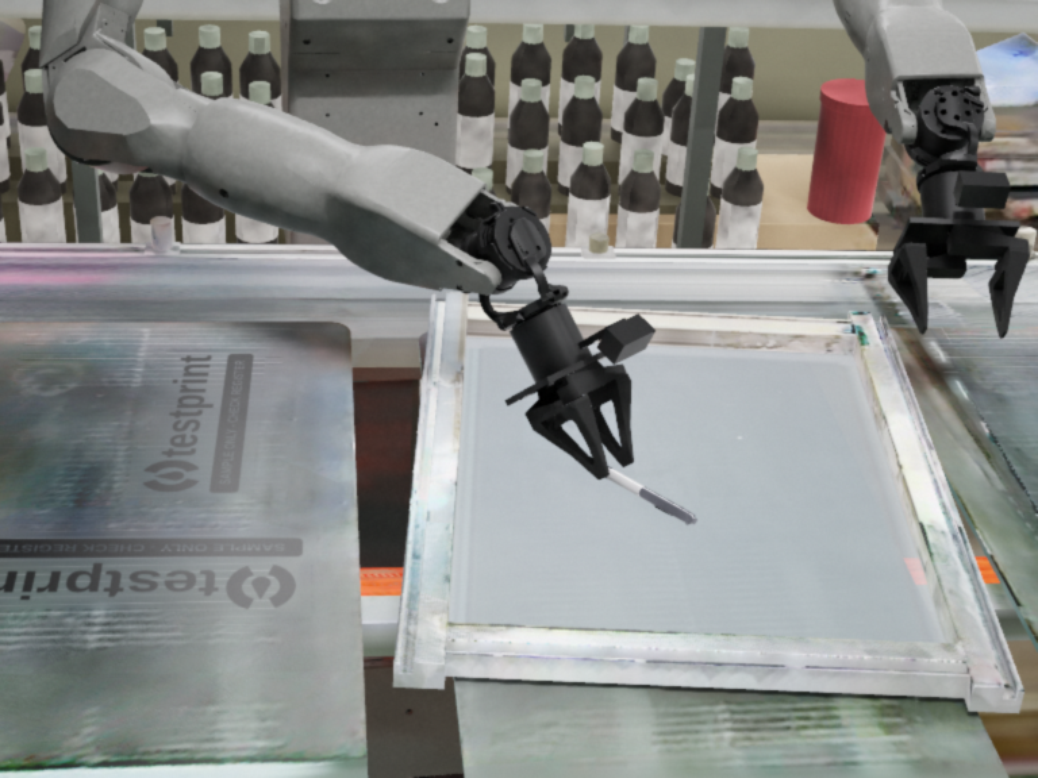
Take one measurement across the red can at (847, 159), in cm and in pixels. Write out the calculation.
Physical size ≈ 28.4 cm
Endpoints: (840, 223), (856, 79)
Size in pixels = √((856 − 840)² + (223 − 79)²) = 145 px
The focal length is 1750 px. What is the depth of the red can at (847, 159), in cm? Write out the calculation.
Depth = focal length × physical size ÷ size in pixels = 1750 × 28.4 ÷ 145 = 342.8 cm
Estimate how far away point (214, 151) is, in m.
1.610
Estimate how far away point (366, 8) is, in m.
1.773
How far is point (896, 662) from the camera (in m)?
1.336
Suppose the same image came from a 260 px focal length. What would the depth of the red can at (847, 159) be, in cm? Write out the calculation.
Depth = focal length × physical size ÷ size in pixels = 260 × 28.4 ÷ 145 = 50.9 cm
